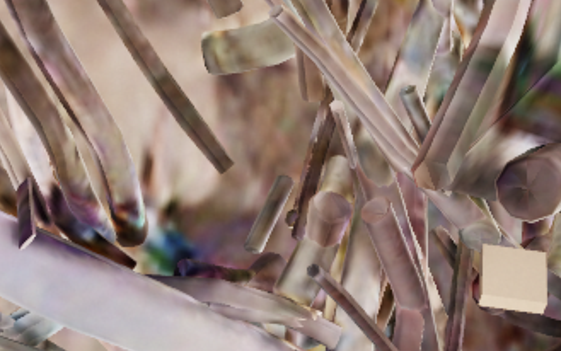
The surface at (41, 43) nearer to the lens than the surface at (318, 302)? yep
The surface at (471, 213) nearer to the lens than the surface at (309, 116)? yep
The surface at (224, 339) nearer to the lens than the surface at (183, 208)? yep
